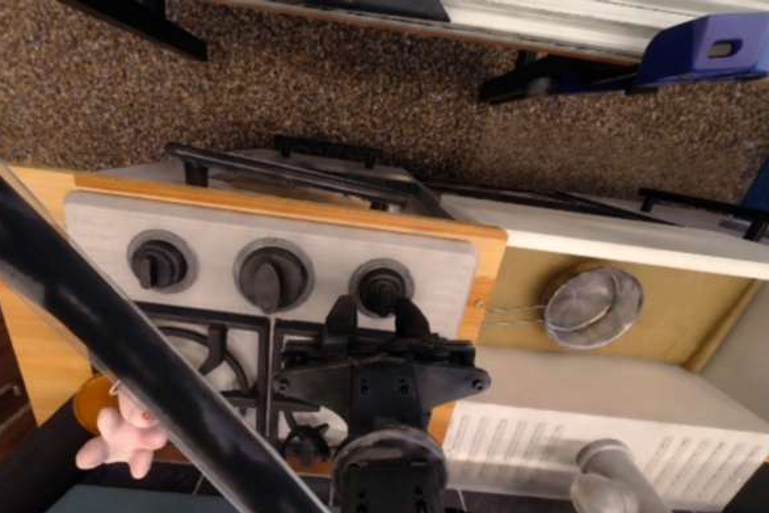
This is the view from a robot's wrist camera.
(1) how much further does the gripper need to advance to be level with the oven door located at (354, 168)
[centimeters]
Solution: About 40.0 centimeters.
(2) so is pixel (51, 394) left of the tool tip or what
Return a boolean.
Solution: True
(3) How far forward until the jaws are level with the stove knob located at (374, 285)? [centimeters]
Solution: About 1.8 centimeters.
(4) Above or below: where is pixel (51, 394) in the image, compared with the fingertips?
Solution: Below.
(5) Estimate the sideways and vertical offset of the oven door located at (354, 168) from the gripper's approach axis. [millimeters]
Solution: Left: 18 millimeters, up: 54 millimeters.
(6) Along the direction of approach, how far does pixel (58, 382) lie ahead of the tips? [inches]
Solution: About 1.8 inches.
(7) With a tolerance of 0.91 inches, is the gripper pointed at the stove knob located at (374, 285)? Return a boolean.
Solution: True
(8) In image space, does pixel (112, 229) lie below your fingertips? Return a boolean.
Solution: False.
